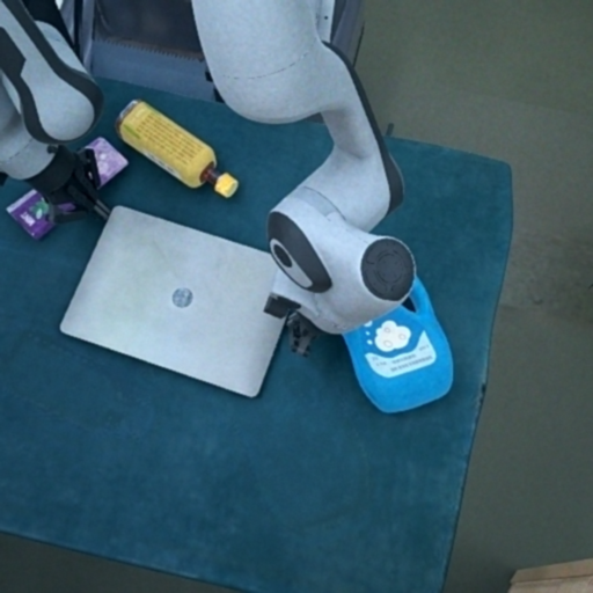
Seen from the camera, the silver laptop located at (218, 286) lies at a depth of five feet.
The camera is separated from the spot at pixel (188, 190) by five feet.
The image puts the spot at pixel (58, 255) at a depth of five feet.
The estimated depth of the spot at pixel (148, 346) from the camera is four feet.
